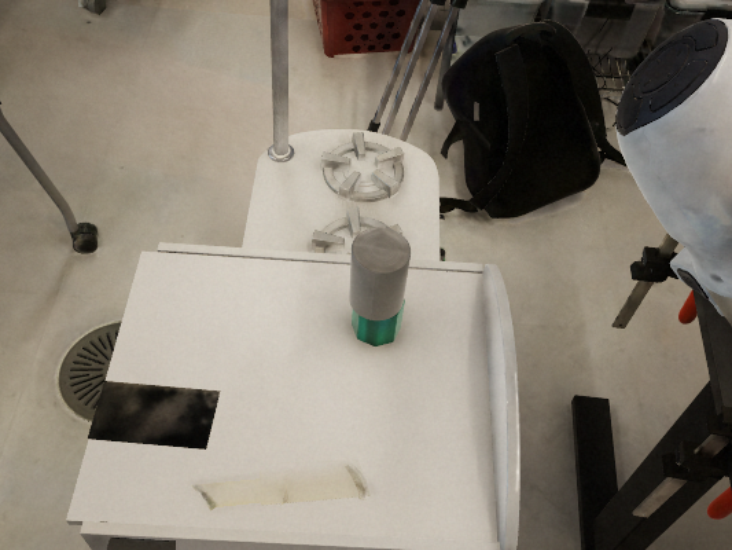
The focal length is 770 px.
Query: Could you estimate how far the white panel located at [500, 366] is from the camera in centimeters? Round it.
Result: approx. 58 cm
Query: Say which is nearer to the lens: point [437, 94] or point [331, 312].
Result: point [331, 312]
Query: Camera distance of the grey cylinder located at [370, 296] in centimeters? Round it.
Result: approx. 57 cm
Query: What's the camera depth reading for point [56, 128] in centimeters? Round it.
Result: approx. 193 cm
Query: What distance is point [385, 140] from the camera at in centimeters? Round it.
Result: approx. 132 cm
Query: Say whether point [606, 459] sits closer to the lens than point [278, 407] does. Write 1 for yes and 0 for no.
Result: 0
